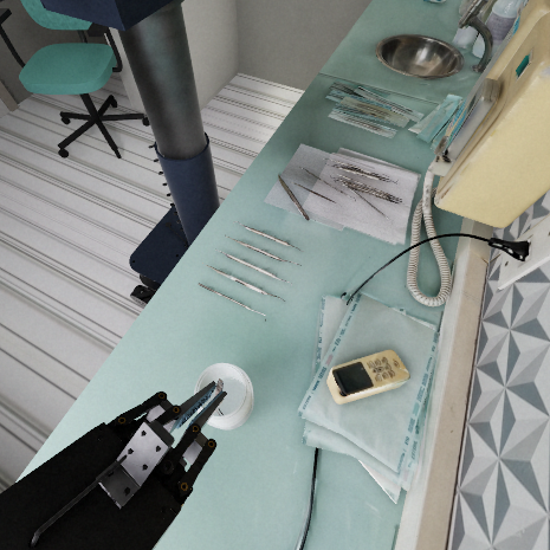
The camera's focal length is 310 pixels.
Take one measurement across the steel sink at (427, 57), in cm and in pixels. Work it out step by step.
Physical size ≈ 28.9 cm
Endpoints: (376, 49), (464, 63)
Size in the image = √((464 − 376)² + (63 − 49)²) = 89 px
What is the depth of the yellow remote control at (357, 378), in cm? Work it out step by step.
Physical size ≈ 12.2 cm
Endpoints: (328, 387), (404, 365)
Size in the image = √((404 − 328)² + (387 − 365)²) = 79 px
Depth = focal length × physical size / size in the image = 310 × 12.2 / 79 = 47.9 cm
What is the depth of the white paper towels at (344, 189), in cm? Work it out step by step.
Physical size ≈ 30.5 cm
Endpoints: (281, 173), (410, 206)
Size in the image = √((410 − 281)² + (206 − 173)²) = 133 px
Depth = focal length × physical size / size in the image = 310 × 30.5 / 133 = 71.1 cm
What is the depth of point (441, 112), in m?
0.844
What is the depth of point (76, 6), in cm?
49.8
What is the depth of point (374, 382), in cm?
45.1
